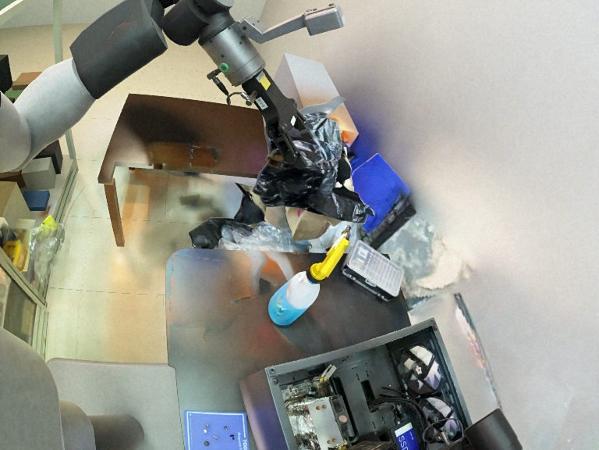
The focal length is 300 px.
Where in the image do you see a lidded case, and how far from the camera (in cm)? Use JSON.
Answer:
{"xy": [360, 262], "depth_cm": 71.6}

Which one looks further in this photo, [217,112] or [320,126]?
[217,112]

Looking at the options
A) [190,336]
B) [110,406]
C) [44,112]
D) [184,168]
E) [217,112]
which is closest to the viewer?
[44,112]

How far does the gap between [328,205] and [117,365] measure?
82.8 cm

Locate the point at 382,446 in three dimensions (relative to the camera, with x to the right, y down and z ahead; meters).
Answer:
(0.140, 0.372, 0.398)

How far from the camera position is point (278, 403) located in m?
0.339

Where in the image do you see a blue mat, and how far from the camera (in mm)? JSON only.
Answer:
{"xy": [240, 437], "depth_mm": 436}

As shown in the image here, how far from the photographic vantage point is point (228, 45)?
1.069ft

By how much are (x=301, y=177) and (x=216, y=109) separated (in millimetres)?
927

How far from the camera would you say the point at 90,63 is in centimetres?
26.9

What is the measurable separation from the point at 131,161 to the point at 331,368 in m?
0.971

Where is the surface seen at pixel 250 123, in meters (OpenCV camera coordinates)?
(-0.231, -0.479, 1.360)

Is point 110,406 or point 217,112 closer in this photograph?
point 110,406

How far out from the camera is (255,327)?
575 mm

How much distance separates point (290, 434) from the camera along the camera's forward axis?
31.9 cm

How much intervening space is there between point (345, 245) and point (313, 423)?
28.9 cm

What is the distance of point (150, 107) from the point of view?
46.45 inches

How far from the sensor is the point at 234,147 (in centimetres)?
122.7

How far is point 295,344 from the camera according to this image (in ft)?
1.918
